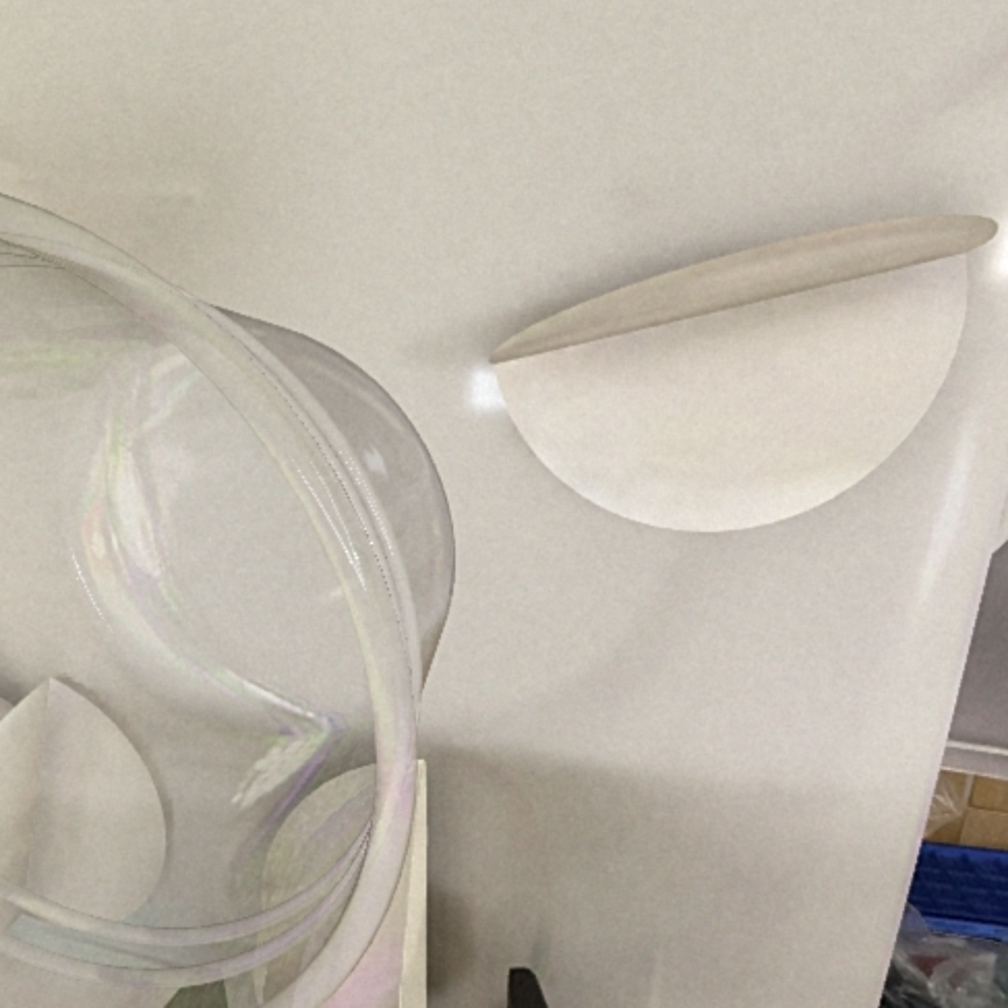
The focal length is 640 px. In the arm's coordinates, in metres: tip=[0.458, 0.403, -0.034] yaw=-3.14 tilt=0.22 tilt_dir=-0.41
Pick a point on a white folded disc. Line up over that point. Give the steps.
White folded disc: at (797, 375)
Spot straight below the gripper: (377, 970)
Offset right in the image ≈ 0.049 m
Offset up in the image ≈ 0.084 m
Image right, in the arm's axes = (cos(yaw), sin(yaw)) = (cos(-3.14), sin(-3.14)) = (-1.000, -0.002)
Image up, in the arm's axes = (-sin(yaw), cos(yaw)) = (0.002, -1.000)
Move = offset right × image right + offset up × image up = 0.049 × (-1.000, -0.002) + 0.084 × (0.002, -1.000) = (-0.049, -0.084) m
New position = tip + move = (0.458, 0.403) + (-0.049, -0.084) = (0.409, 0.319) m
Distance to move = √((-0.049)² + (-0.084)²) = 0.097 m
Lined up before moving (within 0.02 m)? 0.097 ≥ 0.02, so no
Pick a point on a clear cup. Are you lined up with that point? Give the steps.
Clear cup: at (40, 549)
Spot straight below the gripper: (377, 970)
Offset right in the image ≈ -0.053 m
Offset up in the image ≈ 0.058 m
Image right, in the arm's axes = (cos(yaw), sin(yaw)) = (cos(-3.14), sin(-3.14)) = (-1.000, -0.002)
Image up, in the arm's axes = (-sin(yaw), cos(yaw)) = (0.002, -1.000)
Move = offset right × image right + offset up × image up = -0.053 × (-1.000, -0.002) + 0.058 × (0.002, -1.000) = (0.053, -0.058) m
New position = tip + move = (0.458, 0.403) + (0.053, -0.058) = (0.511, 0.345) m
Distance to move = √(0.053² + (-0.058)²) = 0.079 m
Lined up (within 0.02 m)? 0.079 ≥ 0.02, so no
